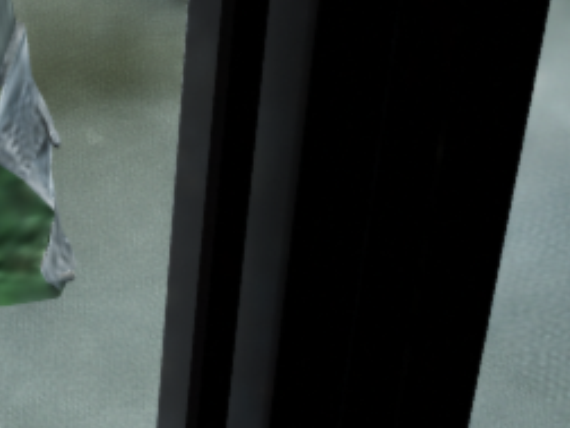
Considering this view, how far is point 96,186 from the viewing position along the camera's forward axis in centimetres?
39.5

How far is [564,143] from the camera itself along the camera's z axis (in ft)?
1.350

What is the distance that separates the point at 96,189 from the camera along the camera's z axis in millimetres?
395

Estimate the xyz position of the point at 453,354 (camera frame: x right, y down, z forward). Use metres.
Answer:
(0.014, 0.011, 0.221)

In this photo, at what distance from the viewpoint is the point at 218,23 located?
20.4 centimetres

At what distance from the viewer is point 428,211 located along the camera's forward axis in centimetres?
21.0

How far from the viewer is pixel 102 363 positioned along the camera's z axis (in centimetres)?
37.0

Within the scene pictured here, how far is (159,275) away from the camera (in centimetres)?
38.3

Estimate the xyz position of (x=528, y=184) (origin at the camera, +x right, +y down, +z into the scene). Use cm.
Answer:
(3.6, -0.4, 40.4)

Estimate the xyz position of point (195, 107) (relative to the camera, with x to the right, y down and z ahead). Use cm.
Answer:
(-0.7, -0.8, 21.3)

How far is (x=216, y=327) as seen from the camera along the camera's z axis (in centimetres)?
23.0

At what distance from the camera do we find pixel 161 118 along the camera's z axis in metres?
0.407
